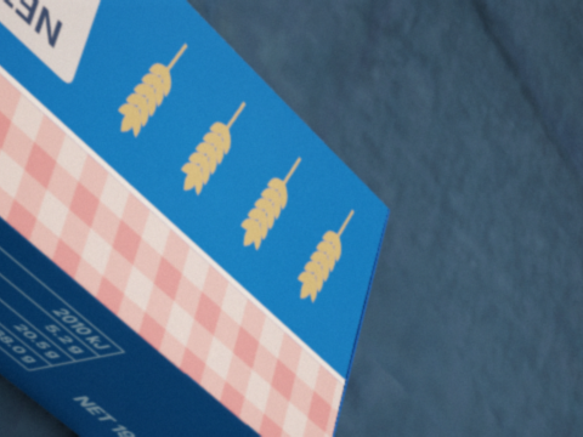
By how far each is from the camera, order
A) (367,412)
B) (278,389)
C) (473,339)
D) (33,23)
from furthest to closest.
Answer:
1. (473,339)
2. (367,412)
3. (278,389)
4. (33,23)

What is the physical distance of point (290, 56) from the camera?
0.734 m

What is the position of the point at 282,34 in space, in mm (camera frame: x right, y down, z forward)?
(-3, -57, 733)

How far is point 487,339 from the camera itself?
0.797 metres

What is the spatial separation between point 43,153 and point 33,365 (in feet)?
0.219

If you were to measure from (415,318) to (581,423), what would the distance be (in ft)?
0.345

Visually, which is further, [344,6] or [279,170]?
[344,6]

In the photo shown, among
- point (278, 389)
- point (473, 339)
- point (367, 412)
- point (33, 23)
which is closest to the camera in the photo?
point (33, 23)

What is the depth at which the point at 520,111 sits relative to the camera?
84.4 centimetres

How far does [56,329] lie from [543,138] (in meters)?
0.321

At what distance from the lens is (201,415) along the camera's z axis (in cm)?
59.7

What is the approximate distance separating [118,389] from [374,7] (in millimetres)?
228

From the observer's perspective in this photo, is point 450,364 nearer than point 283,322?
No

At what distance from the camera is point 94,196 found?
0.565m

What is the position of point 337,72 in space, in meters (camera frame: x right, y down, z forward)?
(0.015, -0.047, 0.753)

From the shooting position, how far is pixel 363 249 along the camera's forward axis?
654 mm

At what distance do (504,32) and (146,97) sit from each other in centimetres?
28.4

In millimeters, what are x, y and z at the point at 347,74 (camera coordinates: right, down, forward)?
(18, -46, 758)

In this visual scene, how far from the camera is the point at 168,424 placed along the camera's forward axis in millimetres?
604

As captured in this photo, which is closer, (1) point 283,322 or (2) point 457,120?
(1) point 283,322

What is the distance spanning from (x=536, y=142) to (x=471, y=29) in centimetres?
5.1

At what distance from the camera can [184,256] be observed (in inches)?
23.15

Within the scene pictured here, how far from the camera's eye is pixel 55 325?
1.882 feet
